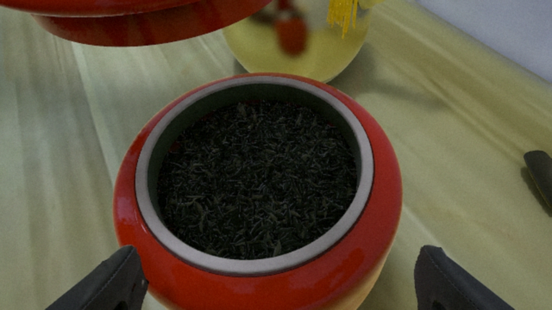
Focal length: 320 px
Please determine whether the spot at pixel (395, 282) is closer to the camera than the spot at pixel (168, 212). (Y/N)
N

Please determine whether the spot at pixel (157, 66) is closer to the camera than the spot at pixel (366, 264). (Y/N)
N

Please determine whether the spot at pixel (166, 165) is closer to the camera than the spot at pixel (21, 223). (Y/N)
Y

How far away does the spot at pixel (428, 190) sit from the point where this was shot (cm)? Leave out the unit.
22.7

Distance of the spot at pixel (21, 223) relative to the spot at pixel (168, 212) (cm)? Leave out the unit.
17.0

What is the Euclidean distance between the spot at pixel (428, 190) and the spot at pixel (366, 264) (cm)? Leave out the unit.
14.1

